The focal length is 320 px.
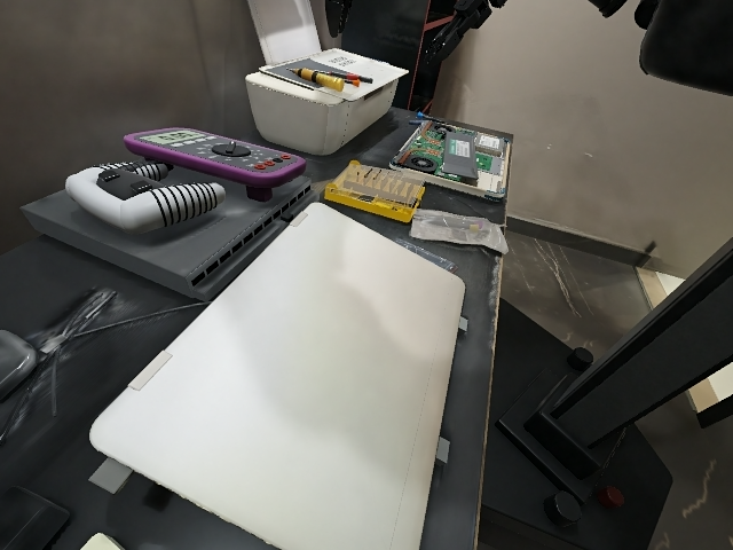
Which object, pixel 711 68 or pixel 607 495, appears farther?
pixel 607 495

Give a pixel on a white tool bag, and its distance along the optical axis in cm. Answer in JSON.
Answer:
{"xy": [440, 219], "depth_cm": 53.4}

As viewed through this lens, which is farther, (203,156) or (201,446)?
(203,156)

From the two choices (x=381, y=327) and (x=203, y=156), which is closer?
(x=381, y=327)

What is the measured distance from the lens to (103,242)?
1.236 ft

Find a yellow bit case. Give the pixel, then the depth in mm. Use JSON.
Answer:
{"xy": [387, 183], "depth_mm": 568}

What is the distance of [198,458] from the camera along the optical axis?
0.212 m

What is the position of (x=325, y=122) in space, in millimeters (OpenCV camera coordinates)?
(-79, -296, 627)

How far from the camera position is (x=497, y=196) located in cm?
61.5

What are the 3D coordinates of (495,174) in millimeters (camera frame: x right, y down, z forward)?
(279, -217, 702)

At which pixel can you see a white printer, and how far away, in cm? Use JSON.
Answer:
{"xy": [297, 123], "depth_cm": 64.5}

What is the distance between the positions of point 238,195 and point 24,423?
0.335 m

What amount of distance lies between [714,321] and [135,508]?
2.244ft

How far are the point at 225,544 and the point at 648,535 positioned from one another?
2.908 ft

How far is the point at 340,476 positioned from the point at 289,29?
88.2cm

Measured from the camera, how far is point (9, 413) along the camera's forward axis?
269 millimetres

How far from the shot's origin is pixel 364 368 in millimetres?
296

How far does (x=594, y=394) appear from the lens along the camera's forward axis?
2.028ft

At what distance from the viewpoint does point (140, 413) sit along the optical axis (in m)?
0.217

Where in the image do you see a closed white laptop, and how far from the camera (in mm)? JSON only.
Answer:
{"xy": [263, 429], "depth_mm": 236}

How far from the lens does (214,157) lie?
0.460m
